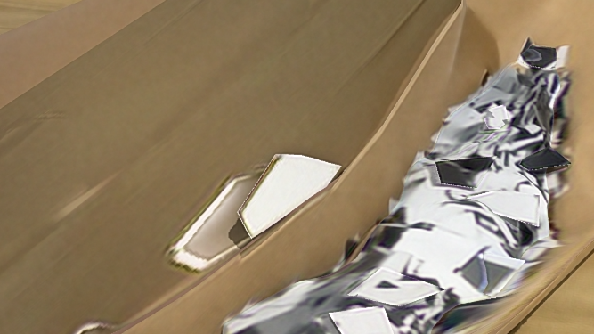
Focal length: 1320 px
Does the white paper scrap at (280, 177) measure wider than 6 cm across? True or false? False
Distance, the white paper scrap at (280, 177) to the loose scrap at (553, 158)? 22.6 cm
